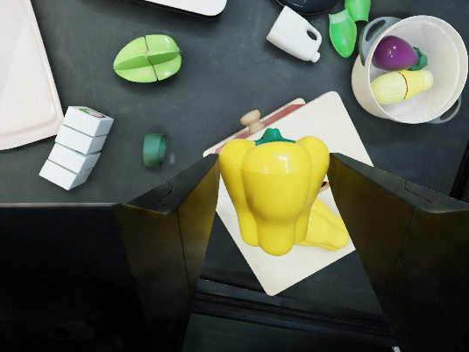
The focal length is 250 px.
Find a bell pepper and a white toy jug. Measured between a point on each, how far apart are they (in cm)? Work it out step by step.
Bell pepper: at (266, 205), depth ≈ 9.8 cm
White toy jug: at (290, 28), depth ≈ 29.3 cm
Gap in the image plane ≈ 16.8 cm
Depth gap = 29.3 - 9.8 = 19.5 cm
Total distance = √(gap in the image plane² + depth gap²) = √(16.8² + 19.5²) = 25.7 cm
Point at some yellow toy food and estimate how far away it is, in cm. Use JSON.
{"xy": [415, 78], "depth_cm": 30.0}
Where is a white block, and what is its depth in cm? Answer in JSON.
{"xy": [74, 139], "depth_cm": 28.6}
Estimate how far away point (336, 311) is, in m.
0.384
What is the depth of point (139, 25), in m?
0.308
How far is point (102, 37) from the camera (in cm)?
30.7
